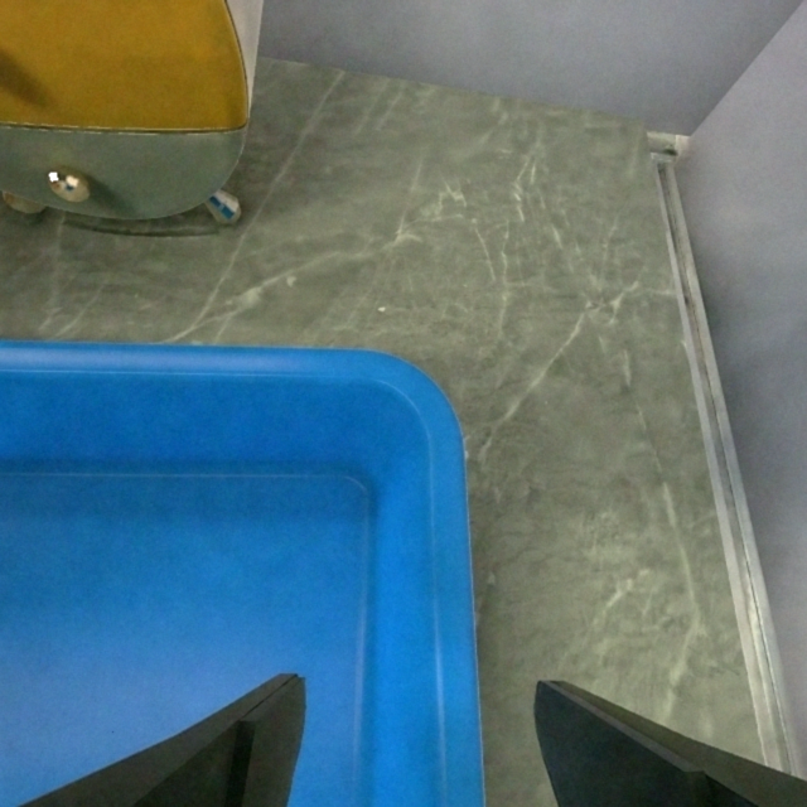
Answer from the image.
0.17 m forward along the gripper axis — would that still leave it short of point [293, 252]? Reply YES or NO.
YES
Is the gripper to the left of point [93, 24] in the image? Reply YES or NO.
NO
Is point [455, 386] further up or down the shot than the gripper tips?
up
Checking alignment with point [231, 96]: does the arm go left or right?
left
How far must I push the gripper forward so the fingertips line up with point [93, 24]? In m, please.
0.162 m
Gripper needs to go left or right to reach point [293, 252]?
left
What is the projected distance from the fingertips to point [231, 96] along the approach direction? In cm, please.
19.7 cm
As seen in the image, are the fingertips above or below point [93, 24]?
below
